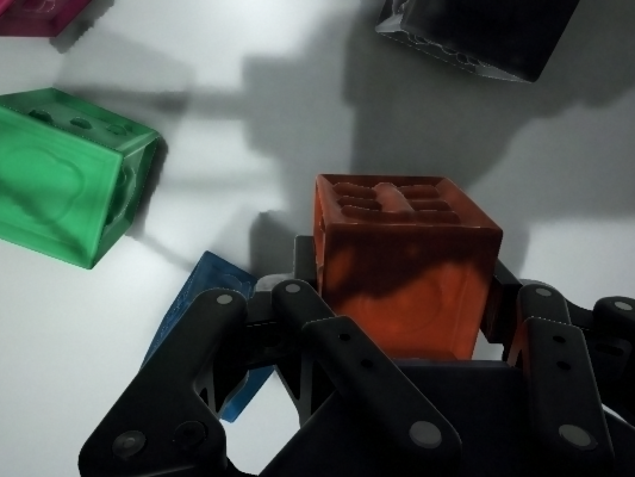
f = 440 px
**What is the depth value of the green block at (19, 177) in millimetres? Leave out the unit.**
167

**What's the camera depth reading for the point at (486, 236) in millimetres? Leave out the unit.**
132

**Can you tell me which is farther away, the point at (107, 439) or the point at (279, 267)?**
point at (279, 267)

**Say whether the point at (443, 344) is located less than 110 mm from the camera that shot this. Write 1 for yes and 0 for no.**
0

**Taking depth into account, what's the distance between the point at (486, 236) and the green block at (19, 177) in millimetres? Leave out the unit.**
171

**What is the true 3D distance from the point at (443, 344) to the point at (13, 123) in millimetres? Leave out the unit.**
174

